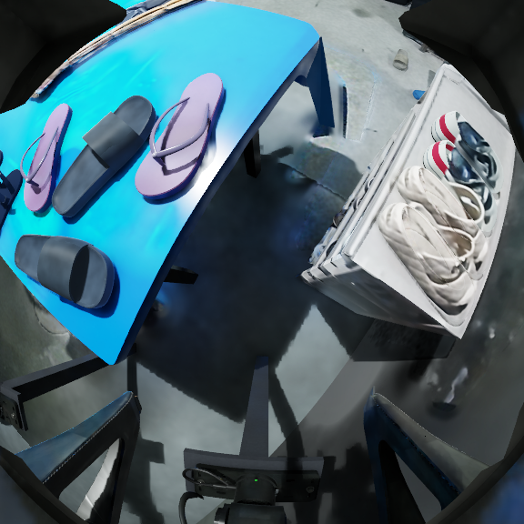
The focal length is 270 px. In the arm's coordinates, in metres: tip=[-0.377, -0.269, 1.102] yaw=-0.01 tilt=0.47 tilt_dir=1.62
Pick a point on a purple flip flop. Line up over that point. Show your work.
Purple flip flop: pixel (195, 121)
Where the gripper would land: (265, 300)
Error right in the picture ≈ -0.114 m
Error up in the picture ≈ 0.312 m
Picture right, in the arm's axes = (cos(yaw), sin(yaw)) = (cos(-0.01), sin(-0.01)) = (1.000, -0.010)
Picture up, in the arm's axes = (-sin(yaw), cos(yaw)) = (0.010, 1.000)
Move = error right × picture right + error up × picture up = -0.114 × (1.000, -0.010) + 0.312 × (0.010, 1.000) = (-0.111, 0.313) m
Target = tip + move = (-0.377, -0.269) + (-0.111, 0.313) = (-0.488, 0.044) m
Distance to move = √((-0.111)² + 0.313²) = 0.332 m
Already lined up (within 0.02 m)? 0.332 ≥ 0.02, so no
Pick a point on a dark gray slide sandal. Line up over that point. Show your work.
Dark gray slide sandal: pixel (43, 255)
Where the gripper would land: (265, 300)
Error right in the picture ≈ -0.346 m
Error up in the picture ≈ 0.086 m
Picture right, in the arm's axes = (cos(yaw), sin(yaw)) = (cos(-0.01), sin(-0.01)) = (1.000, -0.010)
Picture up, in the arm's axes = (-sin(yaw), cos(yaw)) = (0.010, 1.000)
Move = error right × picture right + error up × picture up = -0.346 × (1.000, -0.010) + 0.086 × (0.010, 1.000) = (-0.345, 0.089) m
Target = tip + move = (-0.377, -0.269) + (-0.345, 0.089) = (-0.722, -0.180) m
Distance to move = √((-0.345)² + 0.089²) = 0.356 m
Already lined up (within 0.02 m)? 0.356 ≥ 0.02, so no
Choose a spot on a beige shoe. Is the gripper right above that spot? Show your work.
Beige shoe: pixel (424, 254)
Where the gripper would land: (265, 300)
Error right in the picture ≈ 0.280 m
Error up in the picture ≈ 0.109 m
Picture right, in the arm's axes = (cos(yaw), sin(yaw)) = (cos(-0.01), sin(-0.01)) = (1.000, -0.010)
Picture up, in the arm's axes = (-sin(yaw), cos(yaw)) = (0.010, 1.000)
Move = error right × picture right + error up × picture up = 0.280 × (1.000, -0.010) + 0.109 × (0.010, 1.000) = (0.281, 0.106) m
Target = tip + move = (-0.377, -0.269) + (0.281, 0.106) = (-0.096, -0.163) m
Distance to move = √(0.281² + 0.106²) = 0.300 m
Lined up (within 0.02 m)? 0.300 ≥ 0.02, so no
